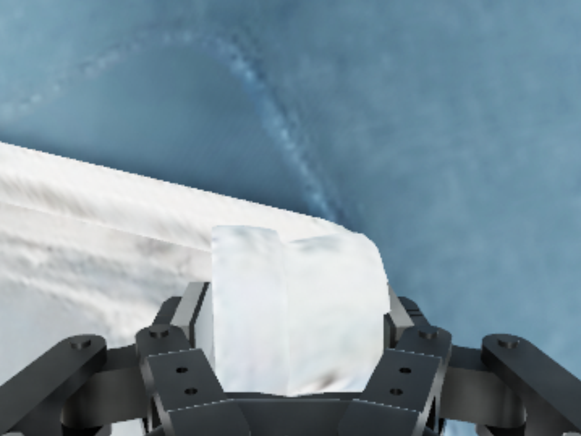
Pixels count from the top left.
1. Need the closer of the white stepped cylinder at pixel x=332, y=360 and point x=303, y=180 to the camera.
the white stepped cylinder at pixel x=332, y=360
2. Need the closer of point x=403, y=112 and point x=376, y=430 to the camera.
point x=376, y=430
3. Say how far the white stepped cylinder at pixel x=332, y=360 is from point x=376, y=430.
70mm
4. Depth reading at point x=7, y=324?
274mm
